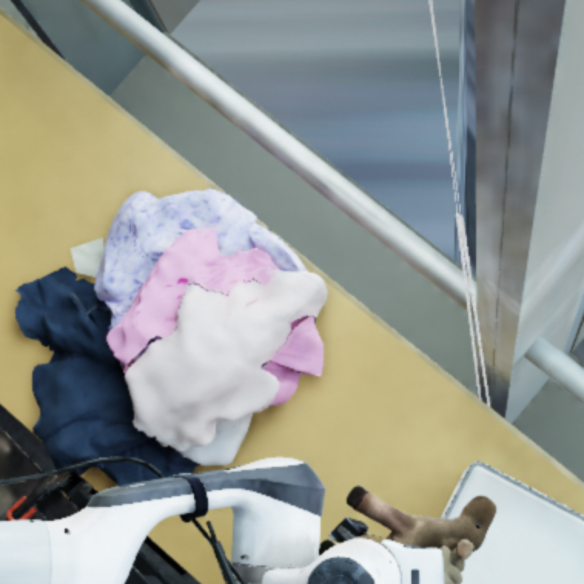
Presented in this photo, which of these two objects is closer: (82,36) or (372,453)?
(372,453)

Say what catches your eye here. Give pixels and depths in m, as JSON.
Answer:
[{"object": "purple patterned clothing", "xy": [139, 251], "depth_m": 2.437}, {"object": "brown plush toy", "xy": [464, 543], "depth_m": 2.077}, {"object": "pale pink clothing", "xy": [225, 350], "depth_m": 2.353}]

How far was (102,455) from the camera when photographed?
2400 mm

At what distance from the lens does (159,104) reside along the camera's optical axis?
3.30 metres

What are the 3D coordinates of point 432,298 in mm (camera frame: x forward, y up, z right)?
(3177, -11, 264)

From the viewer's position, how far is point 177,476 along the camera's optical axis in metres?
1.83

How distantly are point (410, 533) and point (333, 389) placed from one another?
0.40 meters

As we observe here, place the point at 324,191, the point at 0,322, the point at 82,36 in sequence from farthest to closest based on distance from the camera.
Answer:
the point at 82,36 → the point at 0,322 → the point at 324,191

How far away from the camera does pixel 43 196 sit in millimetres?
2539

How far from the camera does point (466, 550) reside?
2070 millimetres

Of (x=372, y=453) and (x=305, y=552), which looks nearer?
(x=305, y=552)

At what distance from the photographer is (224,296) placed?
238.6 cm

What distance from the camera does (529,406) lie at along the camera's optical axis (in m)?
3.12

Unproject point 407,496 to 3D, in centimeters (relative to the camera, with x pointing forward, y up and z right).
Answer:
(240.1, -29.0, 16.3)

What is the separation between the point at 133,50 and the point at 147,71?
0.07 metres

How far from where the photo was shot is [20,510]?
7.915 ft

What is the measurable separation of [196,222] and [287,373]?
0.26 m

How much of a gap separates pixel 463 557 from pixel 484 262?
511 millimetres
